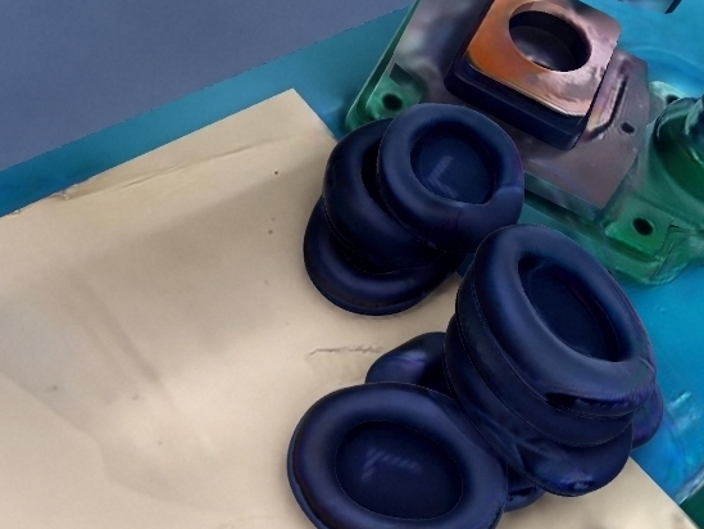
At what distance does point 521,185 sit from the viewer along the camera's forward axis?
0.521 metres

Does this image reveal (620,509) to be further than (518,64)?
No

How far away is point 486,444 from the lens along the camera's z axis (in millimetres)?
446

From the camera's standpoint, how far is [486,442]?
443 millimetres

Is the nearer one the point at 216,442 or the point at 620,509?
the point at 216,442

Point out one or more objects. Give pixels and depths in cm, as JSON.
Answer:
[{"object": "dark blue padded ring", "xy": [371, 487], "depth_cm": 45.9}]

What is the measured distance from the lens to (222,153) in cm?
55.5

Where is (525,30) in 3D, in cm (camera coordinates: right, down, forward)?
(11.0, -14.8, 62.9)

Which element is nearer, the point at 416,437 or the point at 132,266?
the point at 416,437

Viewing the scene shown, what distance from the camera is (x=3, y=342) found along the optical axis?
46.4 cm

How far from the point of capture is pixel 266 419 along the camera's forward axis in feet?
1.569

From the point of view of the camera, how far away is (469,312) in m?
0.435

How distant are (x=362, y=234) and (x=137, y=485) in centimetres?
16.0

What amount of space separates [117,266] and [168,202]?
0.048 m

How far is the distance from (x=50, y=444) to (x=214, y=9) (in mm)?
1311

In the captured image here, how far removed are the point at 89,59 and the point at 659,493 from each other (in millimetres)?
1233

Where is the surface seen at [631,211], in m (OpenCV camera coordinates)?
(0.164, -0.031, 0.587)

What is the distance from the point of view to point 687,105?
59.5 centimetres
